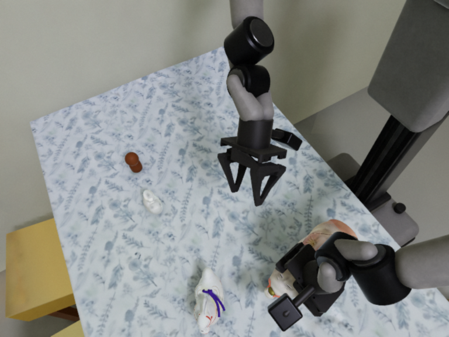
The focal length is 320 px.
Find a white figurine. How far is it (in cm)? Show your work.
Location: (211, 284)
Edges: (208, 332), (211, 269)
Size in the image = sqrt((211 - 208)^2 + (332 - 269)^2) = 63 px
Real size: about 11.6 cm
Distance from the camera = focal length * real size / size in the image = 320 * 11.6 / 63 = 58.9 cm
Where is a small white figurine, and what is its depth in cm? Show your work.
Location: (155, 204)
Edges: (143, 194), (161, 212)
Size in the image = sqrt((161 - 143)^2 + (212 - 194)^2) = 25 px
Real size: about 6.3 cm
Distance from the camera = focal length * real size / size in the image = 320 * 6.3 / 25 = 80.6 cm
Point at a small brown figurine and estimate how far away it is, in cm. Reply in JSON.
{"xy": [130, 157], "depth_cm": 81.5}
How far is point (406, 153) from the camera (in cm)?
95.2
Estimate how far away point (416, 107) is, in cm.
68.2
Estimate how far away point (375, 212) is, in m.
1.331
